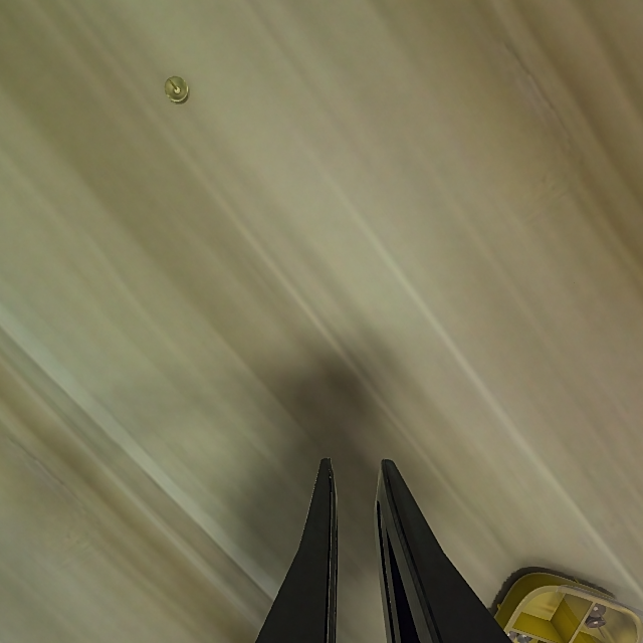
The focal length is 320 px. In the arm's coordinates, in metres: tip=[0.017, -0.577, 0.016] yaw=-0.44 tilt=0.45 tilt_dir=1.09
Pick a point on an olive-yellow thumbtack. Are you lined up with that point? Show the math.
Olive-yellow thumbtack: at (178, 92)
Going straight down, the gripper lands at: (340, 406)
Offset right in the picture ≈ -0.073 m
Offset up in the picture ≈ 0.149 m
Picture right, in the arm's axes = (cos(yaw), sin(yaw)) = (cos(-0.44), sin(-0.44)) = (0.905, -0.426)
Picture up, in the arm's axes = (-sin(yaw), cos(yaw)) = (0.426, 0.905)
Move = offset right · picture right + offset up · picture up = -0.073 · (0.905, -0.426) + 0.149 · (0.426, 0.905) = (-0.003, 0.166) m
Target = tip + move = (0.017, -0.577) + (-0.003, 0.166) = (0.014, -0.411) m
Length of the move = √((-0.003)² + 0.166²) = 0.166 m
Lined up (within 0.02 m)? 0.166 ≥ 0.02, so no
